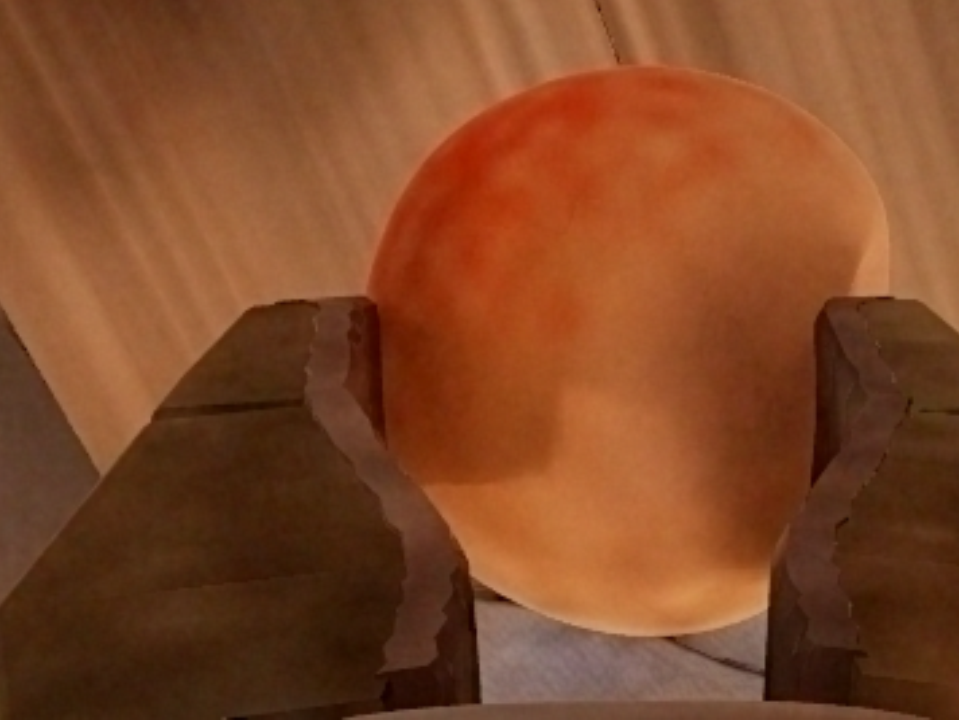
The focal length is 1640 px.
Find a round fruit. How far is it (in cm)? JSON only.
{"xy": [585, 279], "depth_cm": 16.6}
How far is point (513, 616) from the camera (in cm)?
38.2
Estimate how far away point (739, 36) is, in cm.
33.5
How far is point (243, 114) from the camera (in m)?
0.34
